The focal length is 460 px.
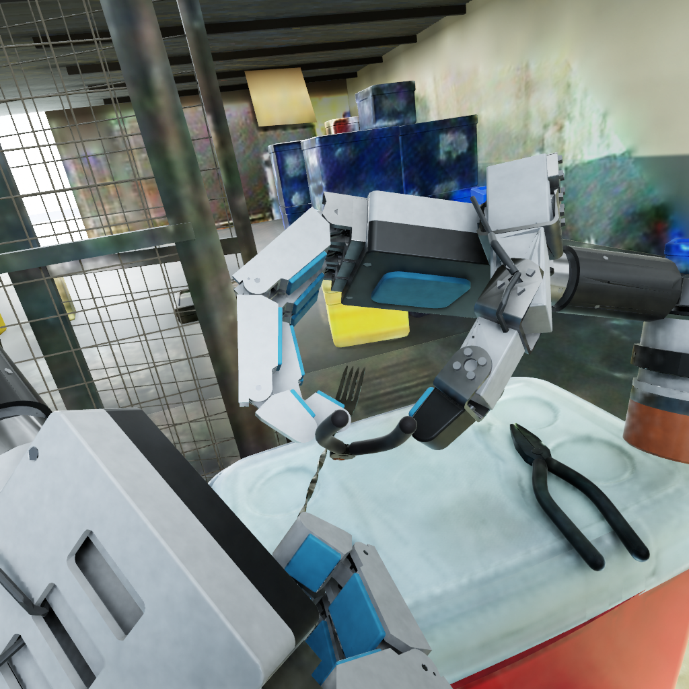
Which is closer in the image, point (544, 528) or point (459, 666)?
point (459, 666)

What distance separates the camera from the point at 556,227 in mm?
222

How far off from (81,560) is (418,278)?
21.5 centimetres

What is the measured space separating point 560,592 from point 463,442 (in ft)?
0.568

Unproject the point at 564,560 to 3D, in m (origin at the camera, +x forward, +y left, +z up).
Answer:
(0.345, -0.164, -0.161)

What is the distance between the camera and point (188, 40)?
33.75 inches

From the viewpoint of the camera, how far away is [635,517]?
1.216 feet

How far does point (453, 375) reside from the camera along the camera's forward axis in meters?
0.213

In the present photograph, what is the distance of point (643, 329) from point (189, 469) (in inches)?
13.80

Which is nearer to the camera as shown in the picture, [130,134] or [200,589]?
[200,589]

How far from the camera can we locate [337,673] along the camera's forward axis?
148 millimetres

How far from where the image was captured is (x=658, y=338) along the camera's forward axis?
0.340m

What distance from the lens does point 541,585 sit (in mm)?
336

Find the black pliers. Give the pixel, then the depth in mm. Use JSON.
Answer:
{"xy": [544, 462], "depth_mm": 428}

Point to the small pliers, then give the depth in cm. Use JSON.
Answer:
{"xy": [329, 444], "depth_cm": 24.5}

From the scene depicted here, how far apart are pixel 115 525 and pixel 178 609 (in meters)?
0.034

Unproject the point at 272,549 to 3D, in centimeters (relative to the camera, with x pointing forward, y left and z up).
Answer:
(39.2, 6.1, -17.4)

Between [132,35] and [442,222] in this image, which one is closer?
[442,222]

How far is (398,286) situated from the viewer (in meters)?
0.294
